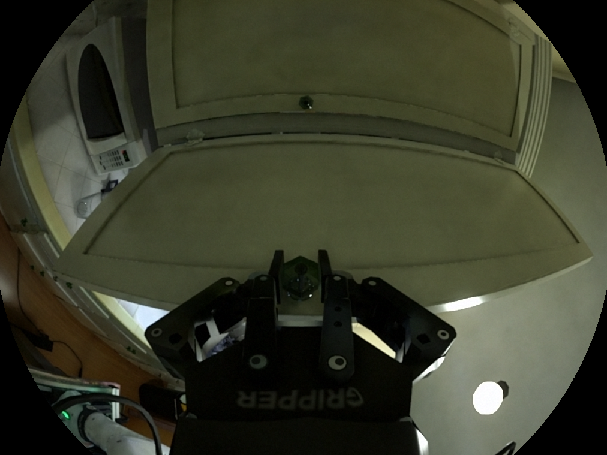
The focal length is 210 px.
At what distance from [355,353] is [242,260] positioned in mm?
147

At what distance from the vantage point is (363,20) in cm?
28.0

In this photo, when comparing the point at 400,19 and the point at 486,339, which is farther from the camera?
the point at 486,339

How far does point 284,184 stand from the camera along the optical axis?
28.8 centimetres

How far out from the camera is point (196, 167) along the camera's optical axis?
1.124 feet

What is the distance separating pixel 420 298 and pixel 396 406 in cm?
12.7

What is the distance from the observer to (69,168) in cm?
34.7

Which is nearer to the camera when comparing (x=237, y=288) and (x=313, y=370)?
(x=313, y=370)

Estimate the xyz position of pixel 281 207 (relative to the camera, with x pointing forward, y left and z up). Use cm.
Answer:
(25.2, 2.7, 2.4)

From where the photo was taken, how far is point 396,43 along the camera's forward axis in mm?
304

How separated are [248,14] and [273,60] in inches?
5.15

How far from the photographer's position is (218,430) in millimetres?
27

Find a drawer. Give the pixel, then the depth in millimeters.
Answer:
[80, 292], 467 millimeters

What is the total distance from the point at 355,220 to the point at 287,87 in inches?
13.11

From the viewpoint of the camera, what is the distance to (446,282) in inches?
6.36

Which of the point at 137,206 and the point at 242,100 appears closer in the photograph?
the point at 137,206

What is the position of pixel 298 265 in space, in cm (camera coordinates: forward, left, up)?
(14.2, 0.3, -2.5)

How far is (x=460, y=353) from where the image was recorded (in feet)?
3.37
